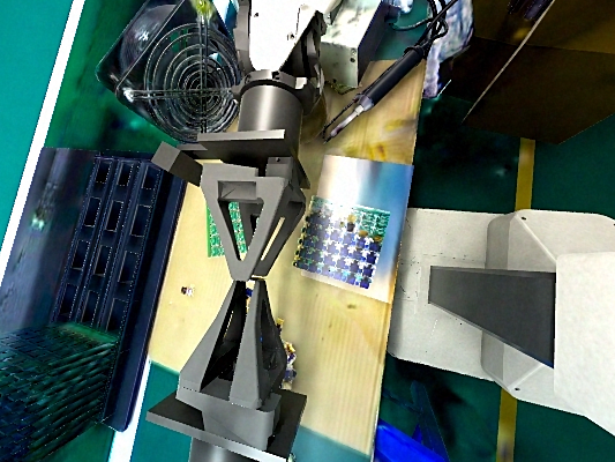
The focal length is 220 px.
[request] closest to cam between the circuit board panel at (369,265) and the dark rectangular tray at (134,222)?
[reply] circuit board panel
[request] If I'm looking through this camera, how far away is the black handled soldering iron at (412,54)? Report lengths in centimetres. Just the number.
[reply] 32.1
[request] Distance of the flat rectangular sheet at (387,196) from the lens? Report lengths in centimetres. Just the number.
[reply] 32.3
[request] Looking at this photo, what's the depth of the point at (575,107)? Report lengths in centimetres. Just the number.
[reply] 79.0
[request] How much further away from here is the point at (486,27) than the point at (197,214)? Report lengths in centimetres. Just the number.
[reply] 41.7
[request] In terms of distance from the camera, does the point at (282,423) exceed the point at (499,183)? Return a boolean.
[reply] false
[request] From where this photo was taken, how far away is the point at (124,161)? Report lengths in centimetres. Just the number.
[reply] 38.7
[request] How far from the camera would you say the point at (142,223) is? Report lengths in centimetres. Just the number.
[reply] 38.1
